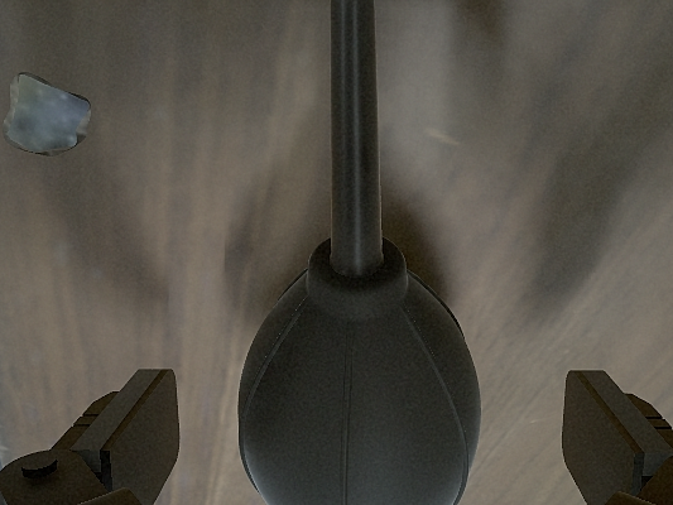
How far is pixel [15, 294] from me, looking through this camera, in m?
Depth: 0.159 metres.
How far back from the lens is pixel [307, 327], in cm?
11.7 centimetres or so.
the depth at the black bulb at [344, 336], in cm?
I'd estimate 11.4 centimetres.
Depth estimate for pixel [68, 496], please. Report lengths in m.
Approximately 0.095 metres.
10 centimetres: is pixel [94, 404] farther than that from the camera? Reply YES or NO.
YES.
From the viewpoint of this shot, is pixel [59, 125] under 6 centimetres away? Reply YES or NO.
NO.
